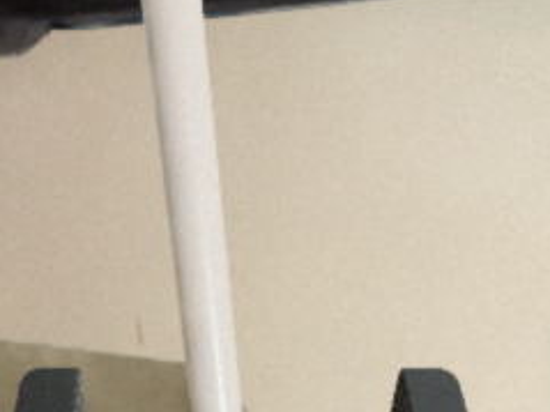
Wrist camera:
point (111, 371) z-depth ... 13.7 in
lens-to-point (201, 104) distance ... 9.9 in
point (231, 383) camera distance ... 11.2 in
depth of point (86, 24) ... 29.3 in
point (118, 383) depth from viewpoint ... 13.7 in
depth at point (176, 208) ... 10.3 in
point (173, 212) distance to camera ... 10.3 in
